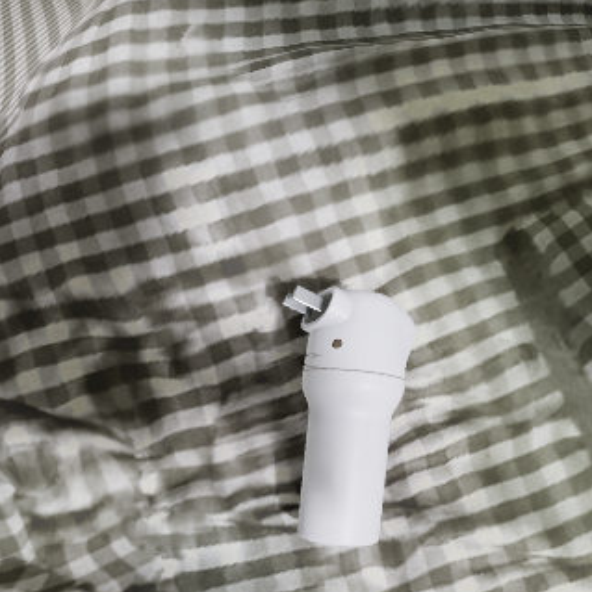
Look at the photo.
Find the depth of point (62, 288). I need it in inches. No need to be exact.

9 inches.

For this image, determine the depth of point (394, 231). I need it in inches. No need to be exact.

10 inches.

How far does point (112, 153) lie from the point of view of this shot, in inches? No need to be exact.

9 inches.

